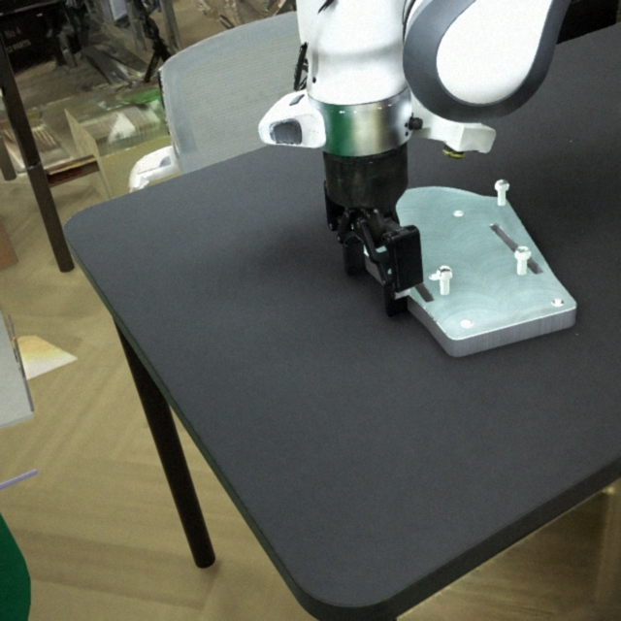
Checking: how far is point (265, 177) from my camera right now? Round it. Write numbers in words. Forty inches
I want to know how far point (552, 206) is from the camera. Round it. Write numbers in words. Thirty-five inches
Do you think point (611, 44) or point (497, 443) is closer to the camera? Point (497, 443)
